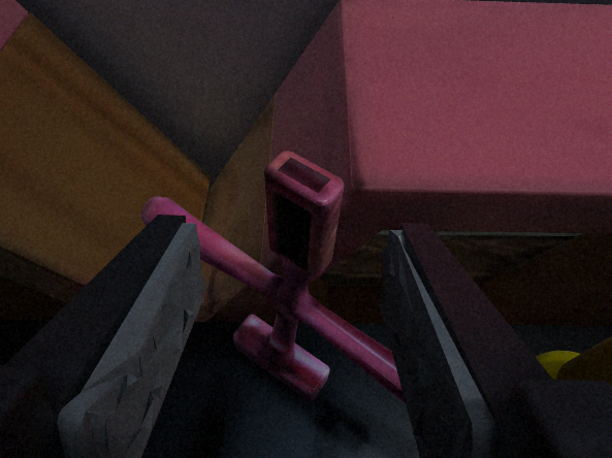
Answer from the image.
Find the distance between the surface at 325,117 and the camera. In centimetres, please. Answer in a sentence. In this image, the depth of the surface at 325,117 is roughly 13.7 cm.
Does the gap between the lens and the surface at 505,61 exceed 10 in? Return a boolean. false
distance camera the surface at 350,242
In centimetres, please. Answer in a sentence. Looking through the camera, the surface at 350,242 is about 12.7 cm away.
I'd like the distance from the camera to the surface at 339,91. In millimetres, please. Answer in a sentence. The depth of the surface at 339,91 is 134 mm.
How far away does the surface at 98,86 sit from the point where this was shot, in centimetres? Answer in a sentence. The surface at 98,86 appears at a camera distance of 18.9 cm.
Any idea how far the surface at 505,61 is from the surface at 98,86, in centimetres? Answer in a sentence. Measured point to point, the surface at 505,61 and the surface at 98,86 are 16.2 cm apart.
